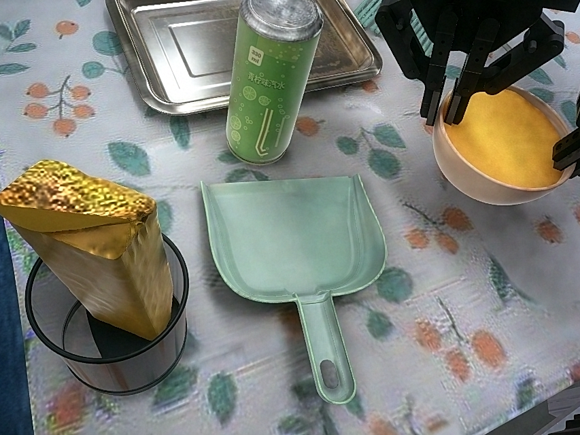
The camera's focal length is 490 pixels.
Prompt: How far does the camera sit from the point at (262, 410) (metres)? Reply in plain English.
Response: Roughly 0.333 m from the viewpoint.

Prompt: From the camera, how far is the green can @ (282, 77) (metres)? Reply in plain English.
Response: It's roughly 0.347 m from the lens.

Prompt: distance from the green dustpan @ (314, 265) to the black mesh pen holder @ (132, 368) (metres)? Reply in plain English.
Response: I'd say 0.167 m.

